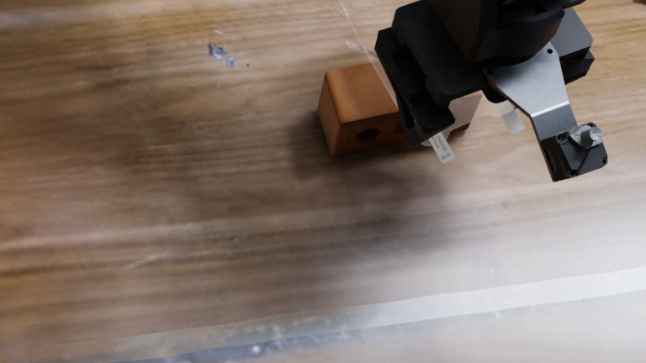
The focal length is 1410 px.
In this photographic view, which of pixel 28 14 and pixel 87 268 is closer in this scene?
pixel 87 268

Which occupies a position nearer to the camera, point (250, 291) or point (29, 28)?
point (250, 291)

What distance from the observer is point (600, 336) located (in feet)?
3.072

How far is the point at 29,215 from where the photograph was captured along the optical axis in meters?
0.930

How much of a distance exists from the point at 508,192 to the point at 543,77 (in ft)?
0.615

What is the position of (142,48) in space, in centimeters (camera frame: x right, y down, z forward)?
(-12.6, -9.3, 99.0)

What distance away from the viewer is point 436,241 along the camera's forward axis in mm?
953

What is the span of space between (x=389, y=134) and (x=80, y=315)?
0.239 metres

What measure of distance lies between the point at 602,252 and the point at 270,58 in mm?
267

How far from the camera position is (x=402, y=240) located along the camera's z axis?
3.118 ft

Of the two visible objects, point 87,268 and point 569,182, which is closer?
point 87,268

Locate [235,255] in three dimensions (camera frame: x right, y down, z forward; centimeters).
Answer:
(-5.8, 4.9, 93.3)

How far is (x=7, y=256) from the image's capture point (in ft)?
3.008

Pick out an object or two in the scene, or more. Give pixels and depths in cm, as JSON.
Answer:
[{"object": "clear plastic screen protector", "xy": [508, 117], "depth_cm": 89.3}]

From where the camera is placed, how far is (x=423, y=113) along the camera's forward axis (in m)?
0.815

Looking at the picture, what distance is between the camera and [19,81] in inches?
38.18

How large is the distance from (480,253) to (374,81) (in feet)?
0.447

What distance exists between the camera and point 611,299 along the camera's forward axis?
0.948 metres
